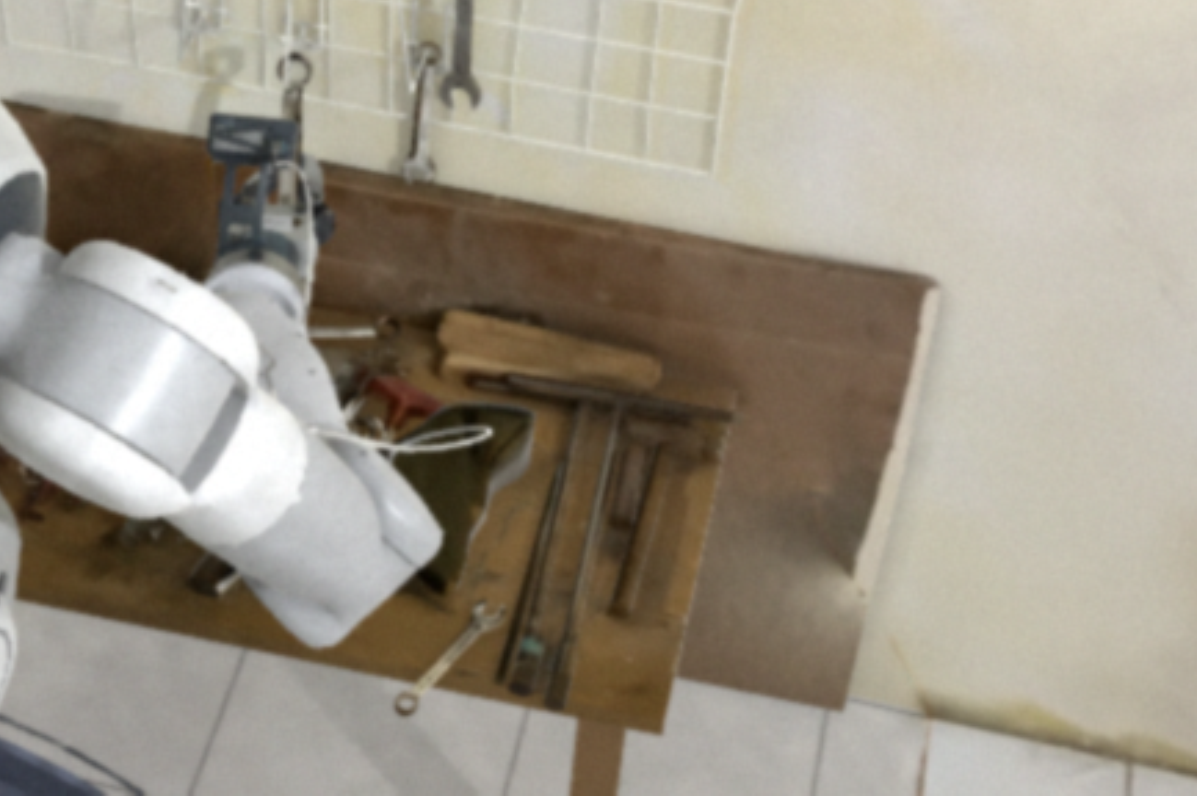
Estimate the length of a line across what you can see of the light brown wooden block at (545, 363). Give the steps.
Physical span ≈ 19.6 cm
Edges: (436, 342), (654, 385)
Span in pixels = √((654 − 436)² + (385 − 342)²) = 222 px
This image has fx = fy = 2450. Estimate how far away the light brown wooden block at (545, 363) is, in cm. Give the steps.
Distance = focal length × physical span / span in pixels = 2450 × 19.6 / 222 = 216.3 cm
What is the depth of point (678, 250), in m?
2.130
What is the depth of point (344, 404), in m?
2.121
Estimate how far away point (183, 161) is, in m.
2.177
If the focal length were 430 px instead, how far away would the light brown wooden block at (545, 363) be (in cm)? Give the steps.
Distance = focal length × physical span / span in pixels = 430 × 19.6 / 222 = 38.0 cm
